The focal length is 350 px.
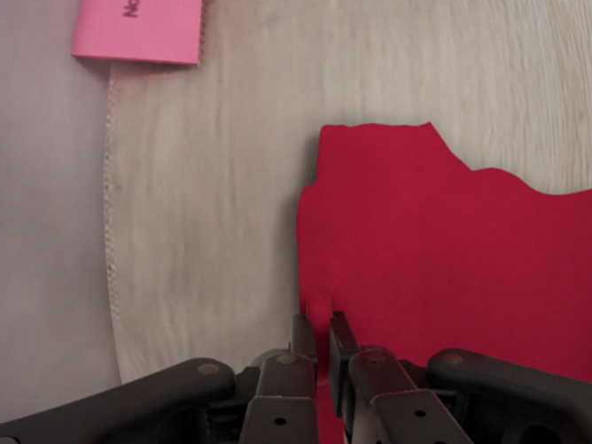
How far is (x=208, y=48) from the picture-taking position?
13.5cm

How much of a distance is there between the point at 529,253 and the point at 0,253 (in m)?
0.209

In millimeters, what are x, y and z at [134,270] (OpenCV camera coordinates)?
(-71, 22, 144)

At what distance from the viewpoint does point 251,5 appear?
0.133 metres

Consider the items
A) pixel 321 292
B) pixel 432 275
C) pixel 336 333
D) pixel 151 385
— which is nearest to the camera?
pixel 151 385

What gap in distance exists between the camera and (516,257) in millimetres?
145

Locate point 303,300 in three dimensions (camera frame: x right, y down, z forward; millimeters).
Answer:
(3, 28, 122)

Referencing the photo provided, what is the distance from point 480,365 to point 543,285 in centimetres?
11.3

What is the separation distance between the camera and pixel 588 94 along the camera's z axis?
0.457ft

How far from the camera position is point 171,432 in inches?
2.74

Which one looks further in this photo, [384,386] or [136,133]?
[136,133]

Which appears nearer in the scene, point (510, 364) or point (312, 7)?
point (510, 364)

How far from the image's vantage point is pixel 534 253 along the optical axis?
14.5 cm

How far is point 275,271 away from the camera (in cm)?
14.6

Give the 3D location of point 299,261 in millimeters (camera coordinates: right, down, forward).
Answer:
(1, 14, 126)

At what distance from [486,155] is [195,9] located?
5.63 inches

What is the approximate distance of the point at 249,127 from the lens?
0.139m

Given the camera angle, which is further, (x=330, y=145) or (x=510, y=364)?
(x=330, y=145)

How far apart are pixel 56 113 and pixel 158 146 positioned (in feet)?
0.153

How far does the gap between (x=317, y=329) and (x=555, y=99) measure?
16.1 cm

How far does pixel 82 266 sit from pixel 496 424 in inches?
5.95

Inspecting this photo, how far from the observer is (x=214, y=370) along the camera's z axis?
73 millimetres

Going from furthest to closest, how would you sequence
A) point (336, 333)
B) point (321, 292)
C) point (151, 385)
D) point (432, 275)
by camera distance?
point (432, 275) > point (321, 292) > point (336, 333) > point (151, 385)
